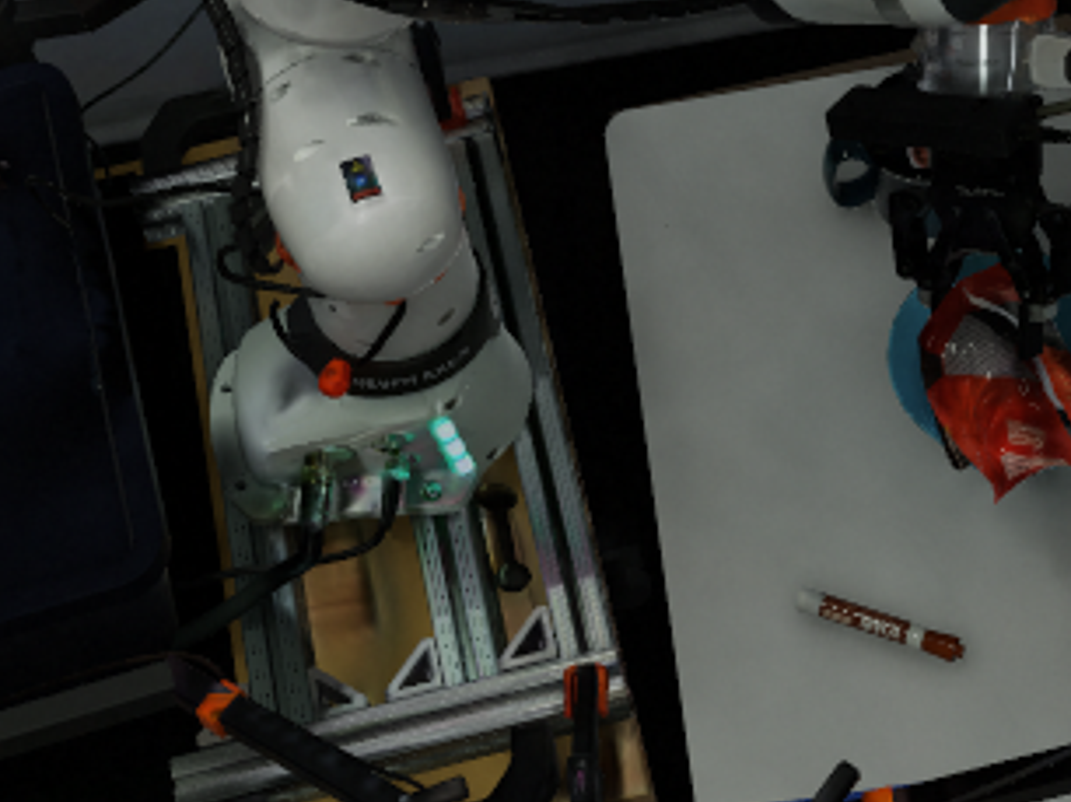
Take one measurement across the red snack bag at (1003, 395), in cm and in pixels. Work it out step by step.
Physical size ≈ 12.9 cm
Edge pixels: (944, 301), (1049, 468)
Size in the image = √((1049 - 944)² + (468 - 301)²) = 197 px
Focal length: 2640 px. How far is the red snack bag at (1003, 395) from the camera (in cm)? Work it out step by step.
Depth = focal length × physical size / size in the image = 2640 × 12.9 / 197 = 172.9 cm
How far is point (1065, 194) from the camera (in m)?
2.027
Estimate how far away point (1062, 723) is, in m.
1.794
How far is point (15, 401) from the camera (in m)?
1.714
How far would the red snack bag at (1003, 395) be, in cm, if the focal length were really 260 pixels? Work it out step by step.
Depth = focal length × physical size / size in the image = 260 × 12.9 / 197 = 17.0 cm
